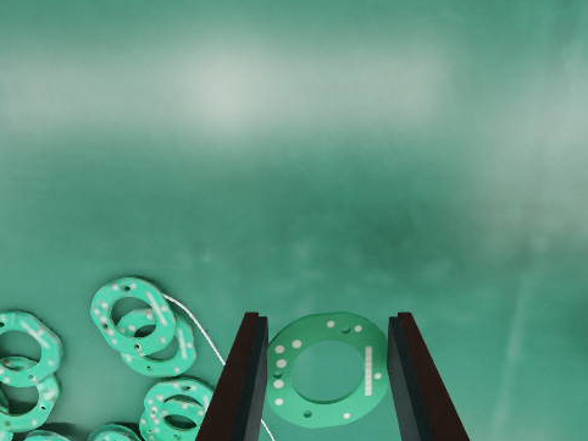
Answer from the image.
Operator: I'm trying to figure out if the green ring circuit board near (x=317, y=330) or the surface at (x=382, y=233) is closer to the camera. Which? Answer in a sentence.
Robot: The nearer to the camera, of the green ring circuit board near (x=317, y=330) and the surface at (x=382, y=233), is the green ring circuit board near (x=317, y=330).
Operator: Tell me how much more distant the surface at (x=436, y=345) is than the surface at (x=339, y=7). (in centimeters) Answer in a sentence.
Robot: The surface at (x=436, y=345) is farther from the camera than the surface at (x=339, y=7) by 6.1 cm.
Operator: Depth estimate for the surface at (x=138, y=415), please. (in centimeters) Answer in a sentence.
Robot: The surface at (x=138, y=415) is at a depth of 25.3 cm.
